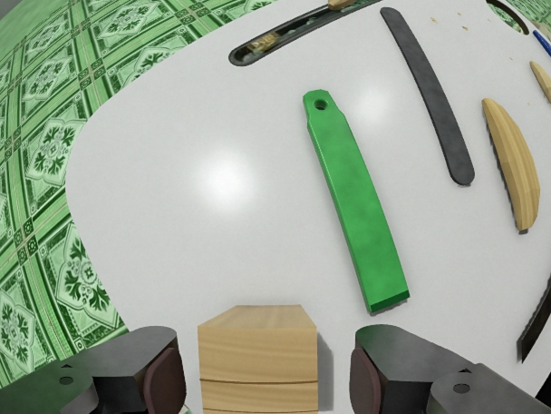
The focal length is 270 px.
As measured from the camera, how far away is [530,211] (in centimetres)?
18.1

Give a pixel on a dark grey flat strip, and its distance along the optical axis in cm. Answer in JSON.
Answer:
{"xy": [449, 135], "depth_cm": 21.7}

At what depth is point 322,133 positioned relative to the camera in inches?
8.35

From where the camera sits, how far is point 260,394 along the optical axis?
91 millimetres

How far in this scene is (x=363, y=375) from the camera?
0.078 m

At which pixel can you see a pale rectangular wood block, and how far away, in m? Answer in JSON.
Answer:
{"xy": [263, 394], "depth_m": 0.091}

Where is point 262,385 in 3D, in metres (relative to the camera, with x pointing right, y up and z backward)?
(-0.006, -0.071, -0.092)

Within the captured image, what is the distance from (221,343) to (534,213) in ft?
0.959

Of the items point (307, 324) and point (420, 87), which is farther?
point (420, 87)

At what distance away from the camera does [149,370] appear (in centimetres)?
7.4

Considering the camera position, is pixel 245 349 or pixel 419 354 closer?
pixel 419 354

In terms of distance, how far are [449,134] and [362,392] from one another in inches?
9.38

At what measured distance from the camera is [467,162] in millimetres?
210

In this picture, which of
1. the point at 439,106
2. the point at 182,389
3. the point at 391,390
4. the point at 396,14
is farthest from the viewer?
the point at 396,14

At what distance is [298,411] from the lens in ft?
0.290

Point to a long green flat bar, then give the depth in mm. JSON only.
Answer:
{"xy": [361, 226], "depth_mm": 192}

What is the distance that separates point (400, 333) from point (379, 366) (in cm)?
2.8

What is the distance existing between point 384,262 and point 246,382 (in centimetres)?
13.3

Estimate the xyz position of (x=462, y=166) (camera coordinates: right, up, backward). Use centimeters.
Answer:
(17.5, 3.5, -20.9)

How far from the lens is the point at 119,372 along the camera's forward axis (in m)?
0.066
